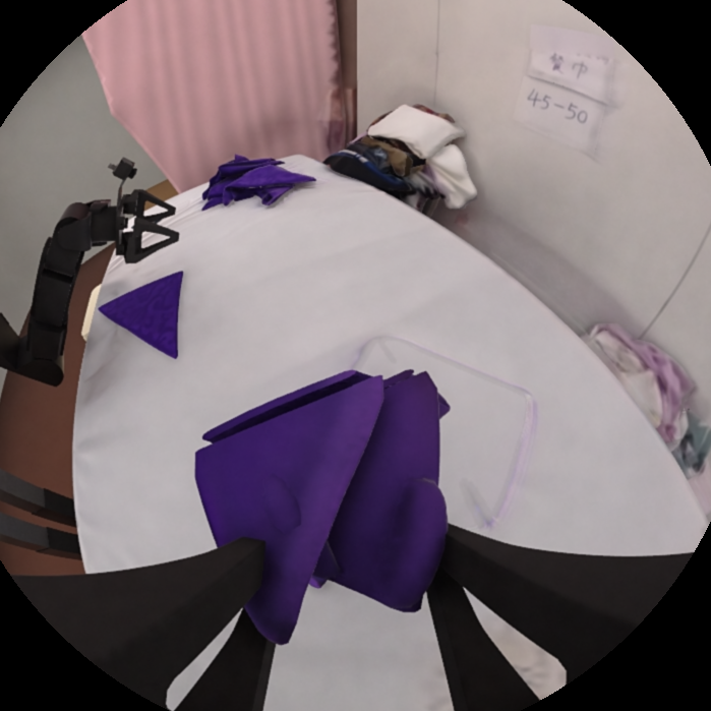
Operator: How far are the surface at (447, 194) and the folded purple napkin at (130, 310) from each other? A rough figure will do.
Robot: About 0.93m.
Operator: Which is the far one, the folded purple napkin at (130, 310) or the surface at (171, 567)?
Robot: The folded purple napkin at (130, 310).
Operator: What's the depth of the surface at (311, 569) in this frame? A rough figure will do.
Robot: About 0.04m.
Operator: How far is the surface at (171, 567) away from the surface at (361, 396)? A rough figure will do.
Robot: About 0.06m.
Operator: whats closer to the camera the surface at (168, 205) or the surface at (361, 396)
Robot: The surface at (361, 396).
